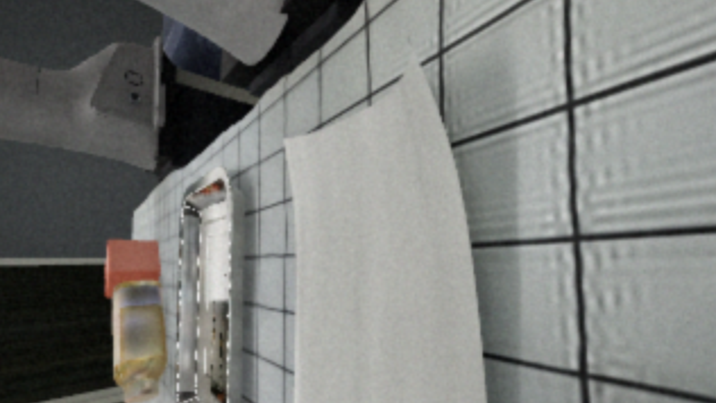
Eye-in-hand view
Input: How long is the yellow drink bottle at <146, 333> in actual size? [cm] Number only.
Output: 15.2
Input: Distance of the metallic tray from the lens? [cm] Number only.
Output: 34.1
